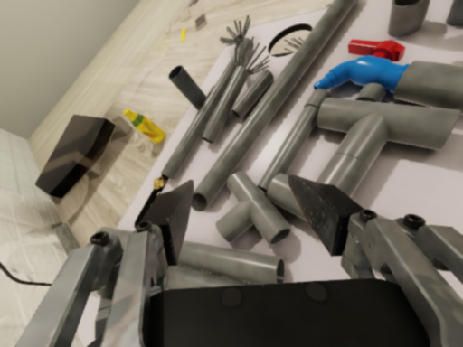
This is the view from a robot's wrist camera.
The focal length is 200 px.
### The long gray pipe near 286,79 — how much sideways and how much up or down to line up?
right by 7.2cm; up by 7.5cm

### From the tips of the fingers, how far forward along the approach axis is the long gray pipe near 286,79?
approximately 15.7cm

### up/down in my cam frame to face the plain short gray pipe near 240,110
up

